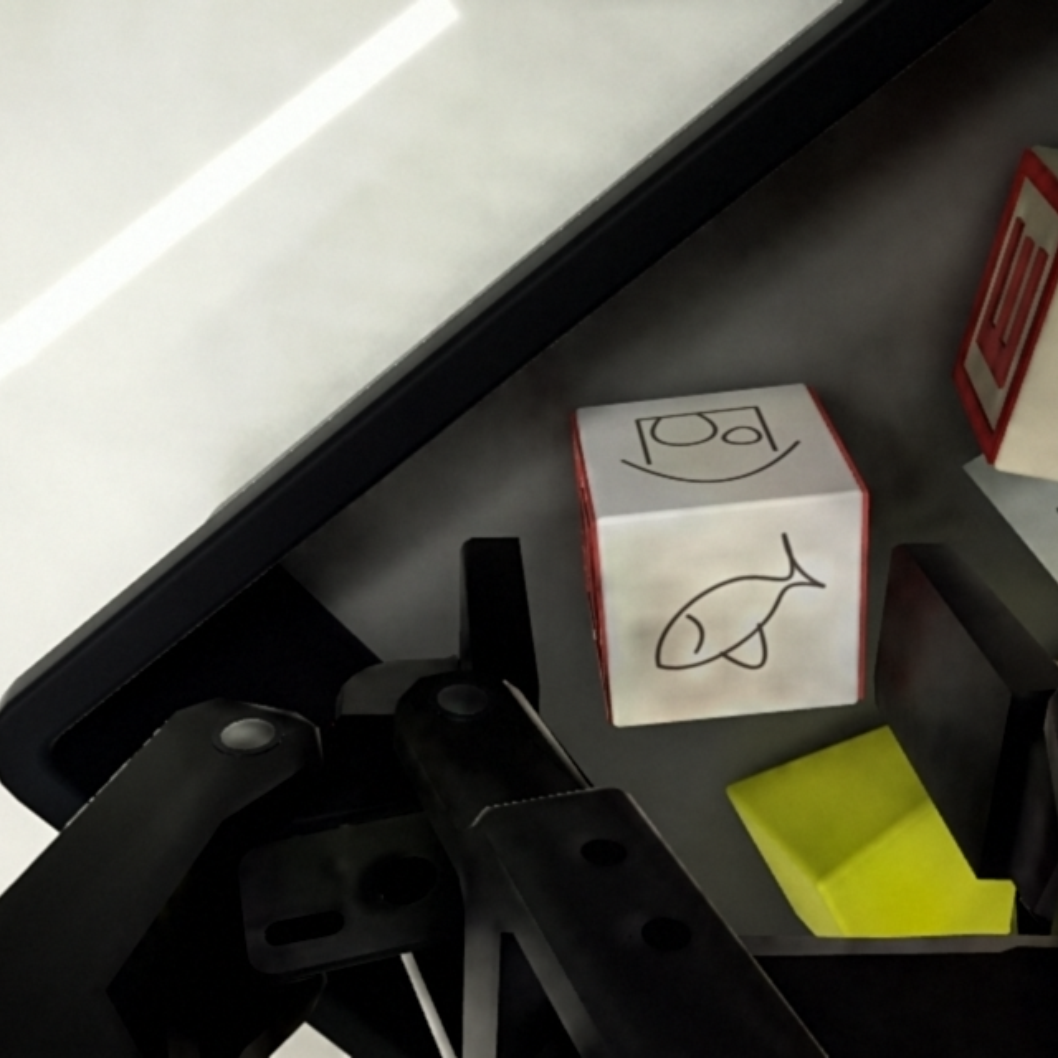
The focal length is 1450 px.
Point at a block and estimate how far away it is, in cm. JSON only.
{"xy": [776, 564], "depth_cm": 16.1}
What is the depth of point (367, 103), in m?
0.17
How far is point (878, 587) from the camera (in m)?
0.20
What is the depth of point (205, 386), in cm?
18.4
